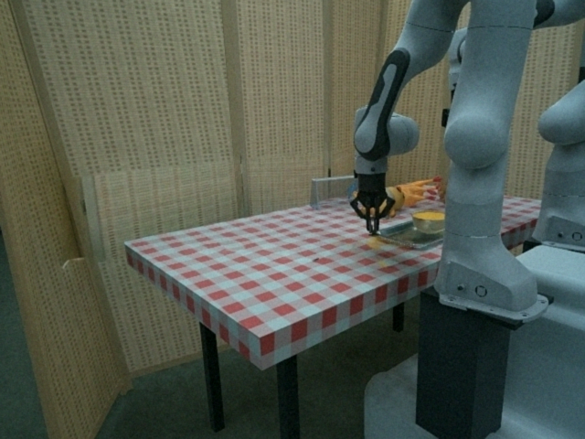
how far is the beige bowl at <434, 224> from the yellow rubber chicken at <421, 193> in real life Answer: ~1.3 ft
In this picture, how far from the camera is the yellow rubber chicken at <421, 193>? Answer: ~5.5 ft
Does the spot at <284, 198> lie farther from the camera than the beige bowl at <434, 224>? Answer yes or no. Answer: yes
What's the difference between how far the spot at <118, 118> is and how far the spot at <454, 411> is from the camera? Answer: ~2.0 ft
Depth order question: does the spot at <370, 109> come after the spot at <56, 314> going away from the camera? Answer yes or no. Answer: no
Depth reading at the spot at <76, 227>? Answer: ~5.0 ft
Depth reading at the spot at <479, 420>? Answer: ~3.0 ft
